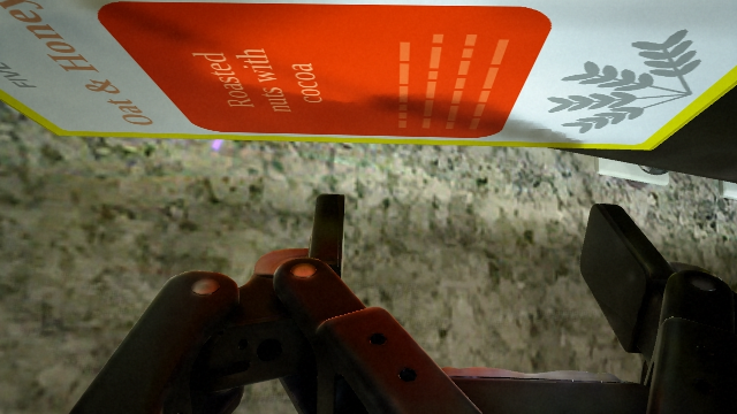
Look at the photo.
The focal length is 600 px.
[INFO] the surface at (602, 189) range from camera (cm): 44
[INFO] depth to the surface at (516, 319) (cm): 39
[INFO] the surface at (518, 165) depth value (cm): 42
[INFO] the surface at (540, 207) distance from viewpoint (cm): 42
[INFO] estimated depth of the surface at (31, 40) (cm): 11
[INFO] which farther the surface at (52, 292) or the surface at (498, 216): surface at (498, 216)
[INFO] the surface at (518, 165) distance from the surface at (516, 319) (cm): 11
